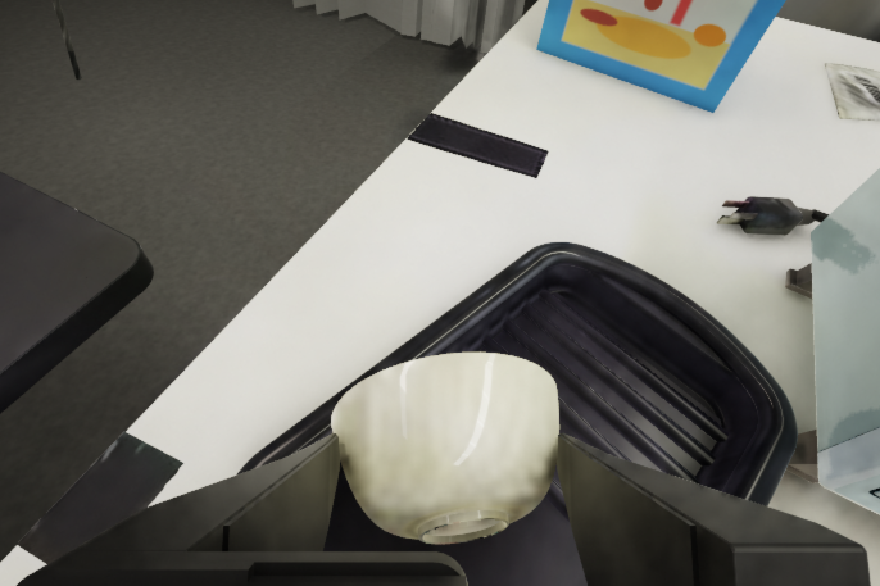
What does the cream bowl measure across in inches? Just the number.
2.6
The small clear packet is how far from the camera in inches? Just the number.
19.4
